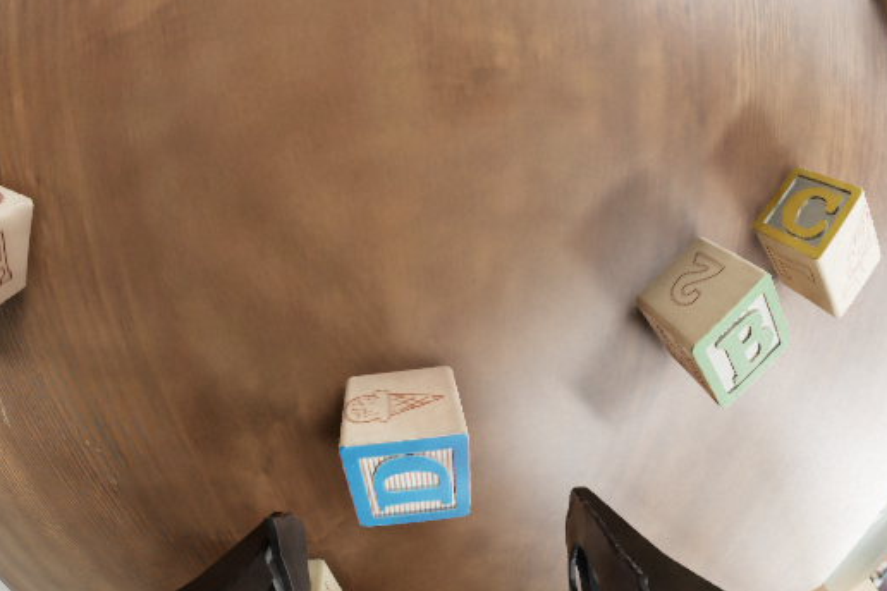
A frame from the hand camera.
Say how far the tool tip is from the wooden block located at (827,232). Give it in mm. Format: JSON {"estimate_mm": 132}
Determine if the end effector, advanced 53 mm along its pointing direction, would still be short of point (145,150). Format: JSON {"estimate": false}
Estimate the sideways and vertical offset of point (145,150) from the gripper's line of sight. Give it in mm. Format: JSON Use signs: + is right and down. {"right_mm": -69, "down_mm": -85}
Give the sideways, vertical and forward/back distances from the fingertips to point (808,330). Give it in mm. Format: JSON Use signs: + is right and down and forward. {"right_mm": 157, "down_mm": -33, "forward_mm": 49}
